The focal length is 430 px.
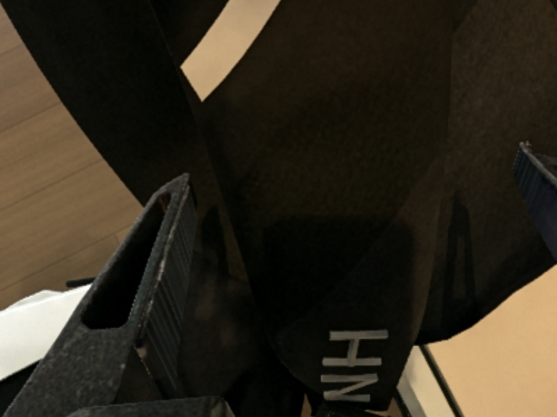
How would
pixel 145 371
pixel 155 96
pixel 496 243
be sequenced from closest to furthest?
pixel 145 371 < pixel 155 96 < pixel 496 243

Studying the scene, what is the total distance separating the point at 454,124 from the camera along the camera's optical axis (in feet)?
0.525

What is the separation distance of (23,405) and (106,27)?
0.389 ft

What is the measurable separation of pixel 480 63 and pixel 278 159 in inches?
3.92

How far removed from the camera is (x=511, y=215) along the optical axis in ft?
0.611

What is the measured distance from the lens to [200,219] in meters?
0.167

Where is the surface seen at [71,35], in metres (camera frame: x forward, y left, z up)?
(0.149, 0.071, 0.060)

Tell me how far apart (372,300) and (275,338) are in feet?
0.111

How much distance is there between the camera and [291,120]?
103mm

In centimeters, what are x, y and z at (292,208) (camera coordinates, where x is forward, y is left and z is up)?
(11.3, -0.4, 0.0)

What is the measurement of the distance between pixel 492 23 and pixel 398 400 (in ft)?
3.112

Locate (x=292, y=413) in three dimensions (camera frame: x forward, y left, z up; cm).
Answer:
(16.7, -0.6, -7.7)

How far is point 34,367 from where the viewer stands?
843 millimetres

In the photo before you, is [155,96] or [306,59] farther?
[155,96]

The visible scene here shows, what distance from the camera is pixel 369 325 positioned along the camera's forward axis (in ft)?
0.451

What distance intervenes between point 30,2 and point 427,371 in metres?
0.328

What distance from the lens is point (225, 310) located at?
16.4 cm

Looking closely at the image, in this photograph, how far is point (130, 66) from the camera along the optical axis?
0.475ft

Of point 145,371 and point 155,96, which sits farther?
point 155,96

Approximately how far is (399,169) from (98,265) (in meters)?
0.986

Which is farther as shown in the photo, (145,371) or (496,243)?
(496,243)

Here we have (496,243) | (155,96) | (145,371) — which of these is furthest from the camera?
(496,243)

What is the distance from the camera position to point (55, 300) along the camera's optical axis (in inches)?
29.18
